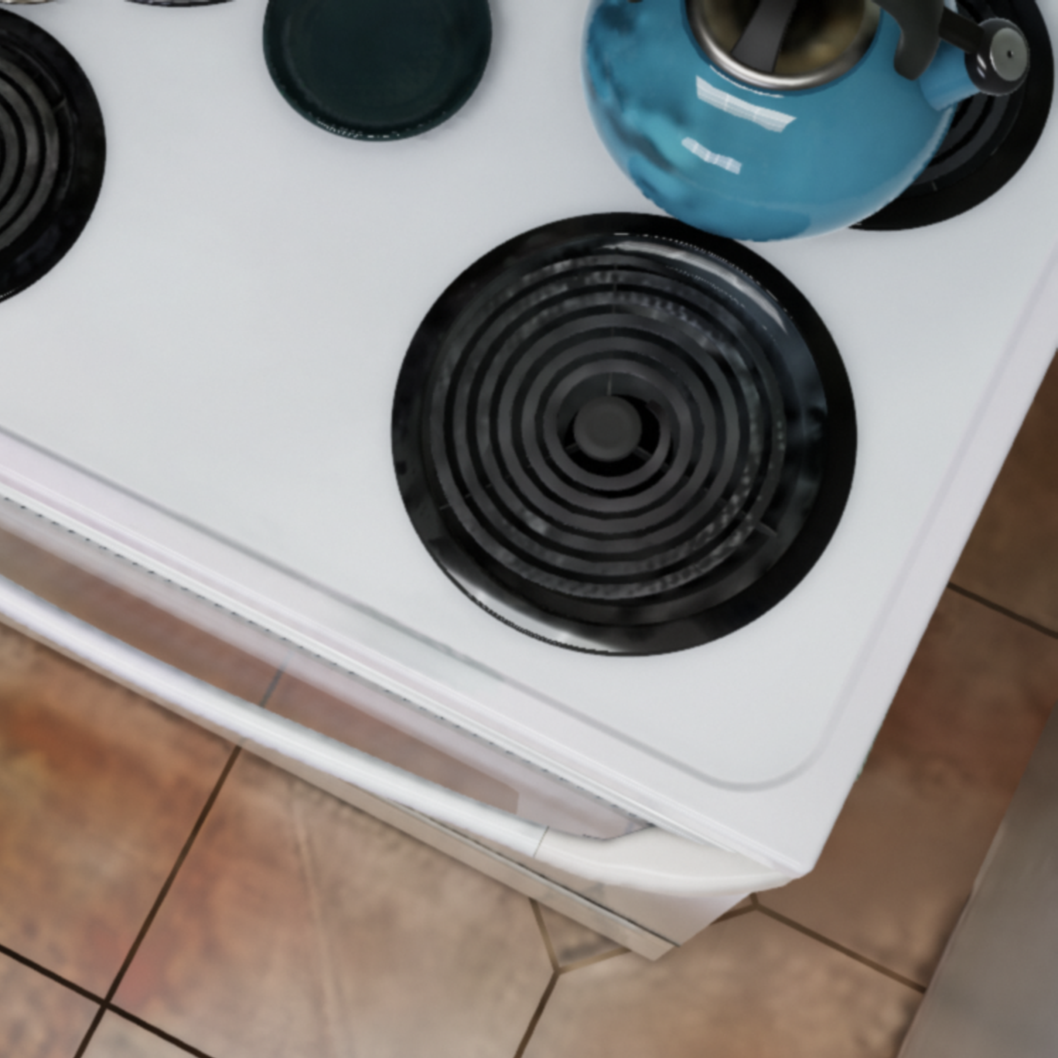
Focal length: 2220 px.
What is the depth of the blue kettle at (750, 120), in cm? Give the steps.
Real size ≈ 18.3 cm
Edge pixels: (591, 120), (951, 120)
Apparent size = 951 − 591 = 360 px
Distance from the camera = focal length × real size / apparent size = 2220 × 18.3 / 360 = 112.8 cm
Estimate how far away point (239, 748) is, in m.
2.056
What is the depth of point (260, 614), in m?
1.224
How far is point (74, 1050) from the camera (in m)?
2.001
